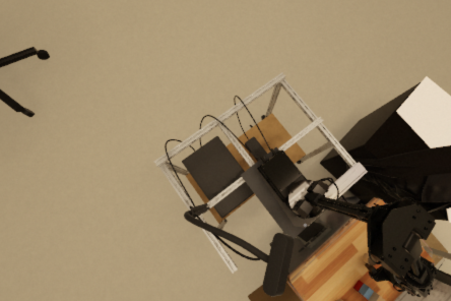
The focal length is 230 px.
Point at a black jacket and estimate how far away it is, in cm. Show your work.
Pixel: (435, 190)
Edges: (429, 148), (438, 208)
Span in pixels = √((438 − 429)² + (208 − 148)²) = 61 px
Actual span ≈ 21.2 cm
Distance = focal length × actual span ÷ span in pixels = 230 × 21.2 ÷ 61 = 79.9 cm
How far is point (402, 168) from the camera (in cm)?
80.4
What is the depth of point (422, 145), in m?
0.856
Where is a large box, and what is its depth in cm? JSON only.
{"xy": [409, 129], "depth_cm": 86.8}
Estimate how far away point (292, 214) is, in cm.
70.0
